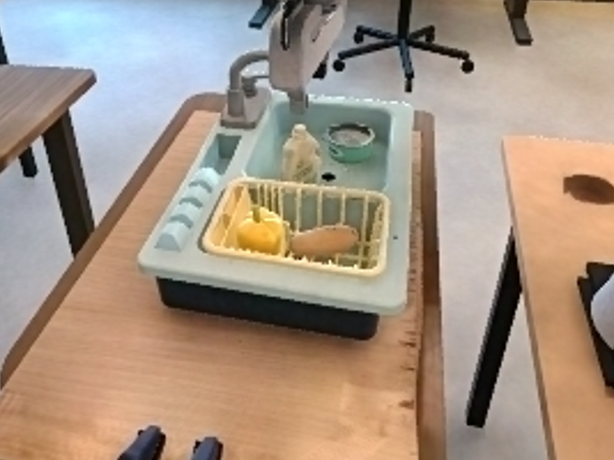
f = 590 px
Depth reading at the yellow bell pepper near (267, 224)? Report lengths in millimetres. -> 600 mm
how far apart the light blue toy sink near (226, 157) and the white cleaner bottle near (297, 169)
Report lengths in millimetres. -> 120 mm
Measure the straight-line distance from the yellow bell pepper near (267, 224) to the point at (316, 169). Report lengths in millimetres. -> 184 mm
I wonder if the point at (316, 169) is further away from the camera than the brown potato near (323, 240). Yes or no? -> Yes
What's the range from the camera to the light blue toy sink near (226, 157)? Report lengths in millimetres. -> 798 mm
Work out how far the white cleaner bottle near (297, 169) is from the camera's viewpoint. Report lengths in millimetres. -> 732 mm
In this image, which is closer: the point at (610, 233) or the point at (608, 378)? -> The point at (608, 378)
